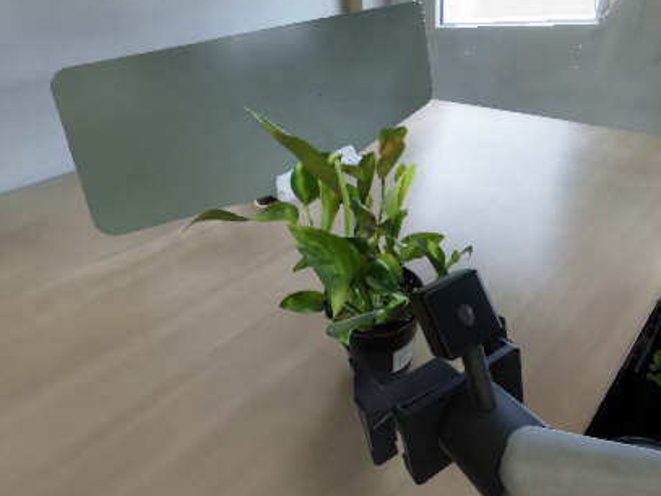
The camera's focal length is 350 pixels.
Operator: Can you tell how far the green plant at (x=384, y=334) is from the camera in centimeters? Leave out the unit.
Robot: 28.6
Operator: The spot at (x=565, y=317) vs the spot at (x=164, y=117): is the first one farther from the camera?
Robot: no
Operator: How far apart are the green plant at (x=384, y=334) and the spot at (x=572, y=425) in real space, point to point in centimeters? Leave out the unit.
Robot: 19.2
